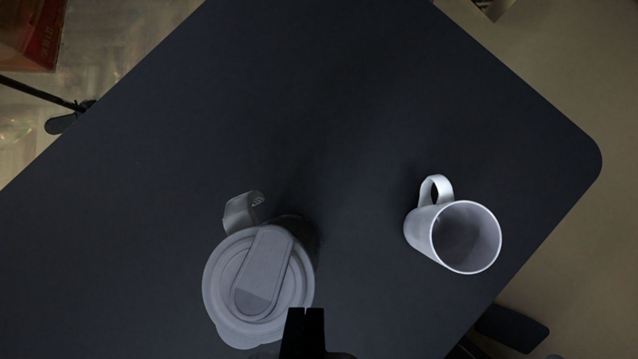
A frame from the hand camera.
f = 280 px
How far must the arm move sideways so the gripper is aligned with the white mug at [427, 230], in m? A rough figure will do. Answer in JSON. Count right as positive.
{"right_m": 0.13}
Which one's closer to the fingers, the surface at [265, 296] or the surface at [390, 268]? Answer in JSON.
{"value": "surface at [265, 296]"}
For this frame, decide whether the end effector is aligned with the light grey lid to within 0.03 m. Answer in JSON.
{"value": false}
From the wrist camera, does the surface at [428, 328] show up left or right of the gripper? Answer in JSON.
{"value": "right"}
